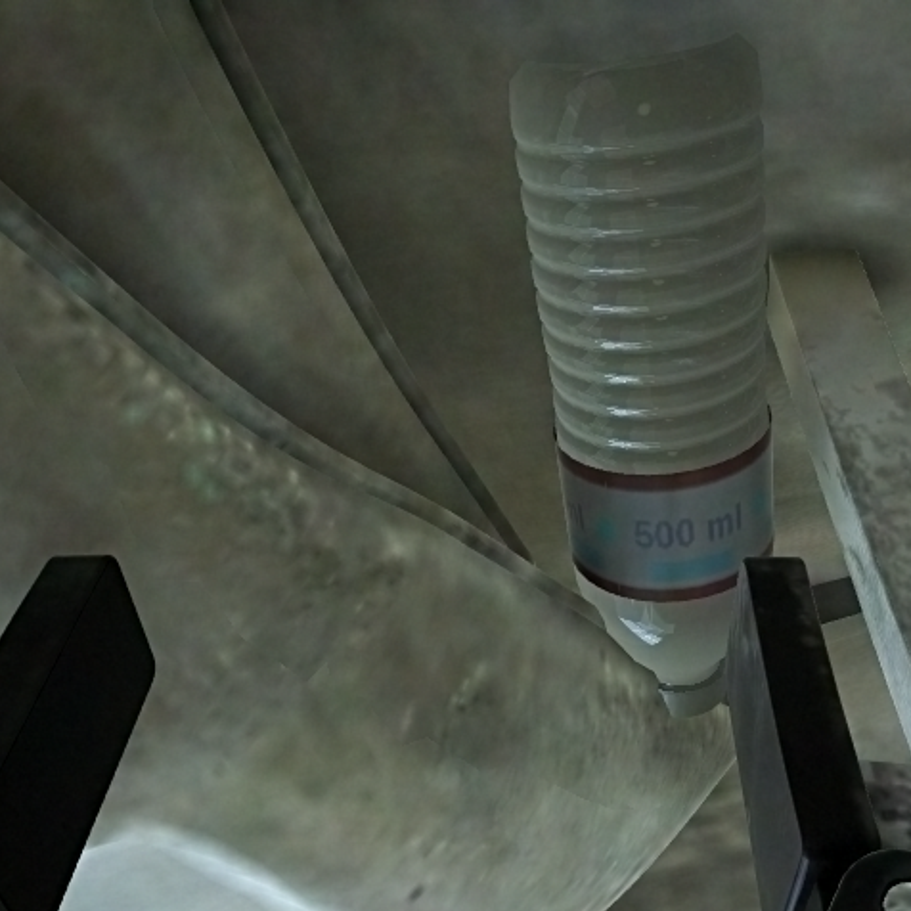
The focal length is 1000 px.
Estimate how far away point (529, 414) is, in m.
0.392
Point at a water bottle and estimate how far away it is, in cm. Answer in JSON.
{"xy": [630, 282], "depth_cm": 23.5}
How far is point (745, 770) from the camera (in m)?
0.112
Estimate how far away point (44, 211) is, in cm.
17.0
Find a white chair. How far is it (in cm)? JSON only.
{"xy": [902, 540], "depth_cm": 26.3}
